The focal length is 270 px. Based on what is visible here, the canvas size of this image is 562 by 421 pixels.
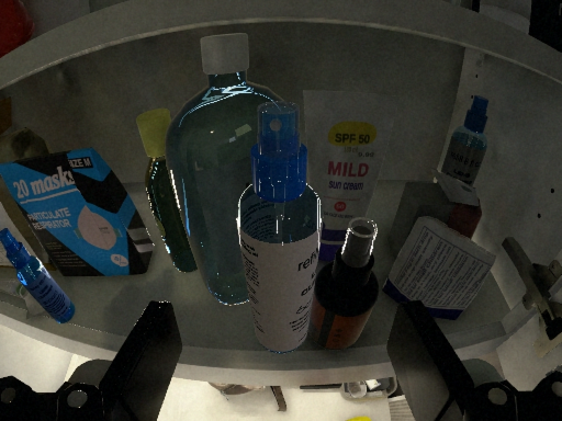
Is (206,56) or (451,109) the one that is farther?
(451,109)

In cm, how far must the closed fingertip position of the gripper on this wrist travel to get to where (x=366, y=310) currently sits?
11.0

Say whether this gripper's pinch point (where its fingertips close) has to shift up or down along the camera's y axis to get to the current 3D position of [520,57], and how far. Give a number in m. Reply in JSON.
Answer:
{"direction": "up", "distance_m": 0.101}

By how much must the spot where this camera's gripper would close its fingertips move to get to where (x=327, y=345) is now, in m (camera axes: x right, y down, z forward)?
(0.037, 0.078, 0.121)

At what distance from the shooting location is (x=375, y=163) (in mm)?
230

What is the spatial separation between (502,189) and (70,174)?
0.459m

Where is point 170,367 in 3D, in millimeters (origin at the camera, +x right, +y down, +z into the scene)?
(-34, 48, 70)

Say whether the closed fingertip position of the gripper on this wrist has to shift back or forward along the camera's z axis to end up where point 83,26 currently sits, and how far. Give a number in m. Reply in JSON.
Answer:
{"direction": "back", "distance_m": 0.019}

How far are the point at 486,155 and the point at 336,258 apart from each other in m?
0.276

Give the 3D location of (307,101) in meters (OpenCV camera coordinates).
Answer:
(0.021, -0.087, 0.205)

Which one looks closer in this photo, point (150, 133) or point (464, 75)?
point (150, 133)

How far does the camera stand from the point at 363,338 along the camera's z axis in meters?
0.227

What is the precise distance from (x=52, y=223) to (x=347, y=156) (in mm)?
303

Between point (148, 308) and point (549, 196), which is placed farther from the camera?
point (549, 196)

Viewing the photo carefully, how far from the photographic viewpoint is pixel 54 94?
1.052 feet

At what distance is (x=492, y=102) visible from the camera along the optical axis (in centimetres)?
25.6

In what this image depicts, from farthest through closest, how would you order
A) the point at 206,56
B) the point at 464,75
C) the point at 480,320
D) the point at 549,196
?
the point at 464,75, the point at 480,320, the point at 549,196, the point at 206,56

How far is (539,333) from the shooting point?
0.150 m

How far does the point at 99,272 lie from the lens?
27.2cm

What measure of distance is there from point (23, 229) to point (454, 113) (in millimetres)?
661

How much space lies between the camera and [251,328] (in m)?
0.239

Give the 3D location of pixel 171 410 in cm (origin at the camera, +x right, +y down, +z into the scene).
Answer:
(-29.5, 54.1, 56.2)

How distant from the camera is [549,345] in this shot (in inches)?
5.21

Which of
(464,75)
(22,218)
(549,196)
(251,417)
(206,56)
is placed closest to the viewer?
(206,56)

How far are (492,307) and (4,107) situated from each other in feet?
2.209

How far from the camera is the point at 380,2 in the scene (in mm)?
69

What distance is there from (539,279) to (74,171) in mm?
430
